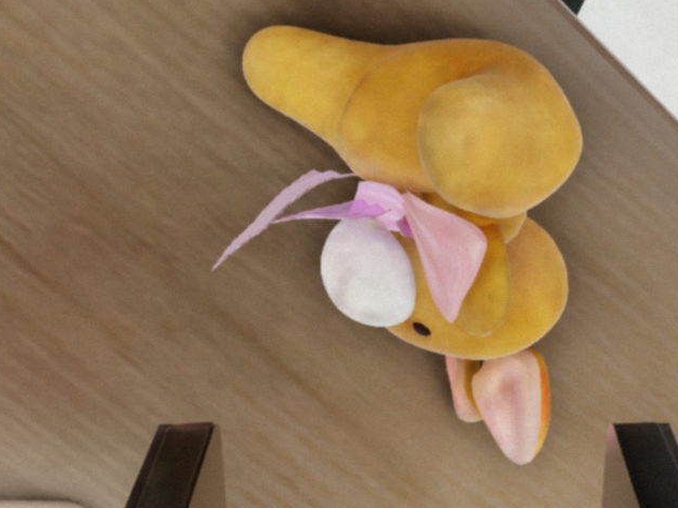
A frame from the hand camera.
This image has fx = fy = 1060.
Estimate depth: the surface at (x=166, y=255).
19.9 cm

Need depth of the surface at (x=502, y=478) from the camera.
21.6 cm

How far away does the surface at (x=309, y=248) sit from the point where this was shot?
19.7 cm

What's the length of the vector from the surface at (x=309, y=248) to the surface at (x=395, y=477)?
5.4 cm

